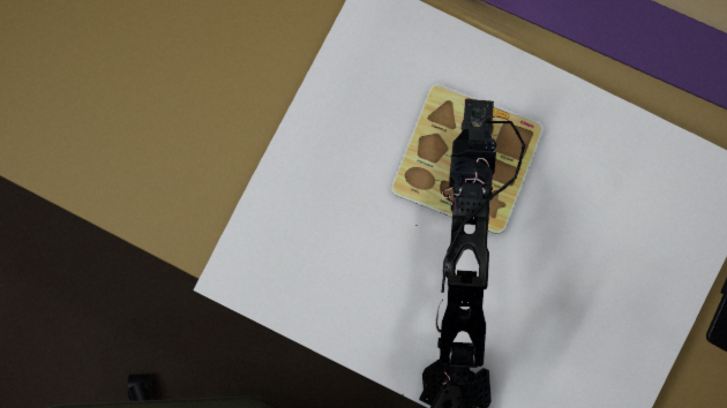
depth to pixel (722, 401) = 2.38 meters
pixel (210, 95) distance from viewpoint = 2.49 meters
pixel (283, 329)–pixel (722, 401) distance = 0.67 meters
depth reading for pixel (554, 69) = 2.45 meters
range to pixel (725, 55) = 2.45 meters
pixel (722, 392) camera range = 2.38 meters
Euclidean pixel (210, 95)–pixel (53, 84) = 0.25 meters
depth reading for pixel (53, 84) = 2.50 meters
